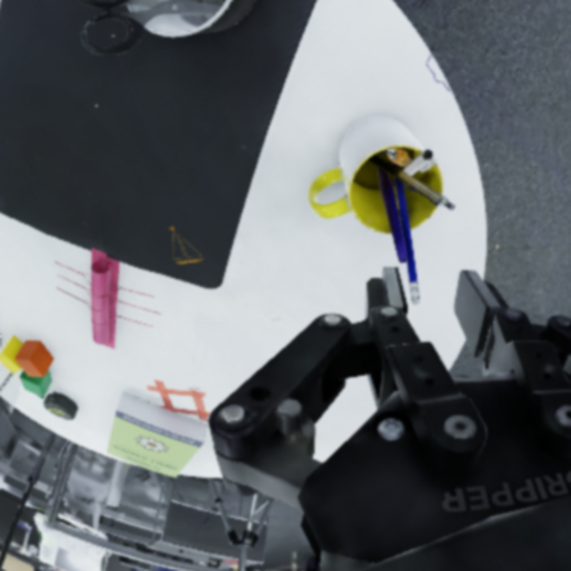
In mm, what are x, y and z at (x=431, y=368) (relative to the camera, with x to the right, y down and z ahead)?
(35, 21, 86)

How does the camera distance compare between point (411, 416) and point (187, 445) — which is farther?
point (187, 445)

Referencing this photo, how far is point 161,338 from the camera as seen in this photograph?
57.2cm

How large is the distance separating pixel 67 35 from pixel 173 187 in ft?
0.704

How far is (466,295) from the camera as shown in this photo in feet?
0.472

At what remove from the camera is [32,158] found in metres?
0.393

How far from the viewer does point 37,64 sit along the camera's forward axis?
319 mm

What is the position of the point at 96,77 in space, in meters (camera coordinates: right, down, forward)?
(-0.211, -0.210, 0.329)

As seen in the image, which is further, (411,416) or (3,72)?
(3,72)

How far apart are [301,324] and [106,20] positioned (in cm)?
44.8

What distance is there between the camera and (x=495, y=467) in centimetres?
6.4

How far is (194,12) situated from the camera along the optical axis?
244 mm

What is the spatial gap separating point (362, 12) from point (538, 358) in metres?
0.333

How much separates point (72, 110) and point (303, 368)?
41.5 centimetres

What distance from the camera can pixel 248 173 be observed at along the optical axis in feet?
1.282

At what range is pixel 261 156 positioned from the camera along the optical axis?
380mm

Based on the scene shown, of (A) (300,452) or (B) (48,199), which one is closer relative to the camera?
(A) (300,452)
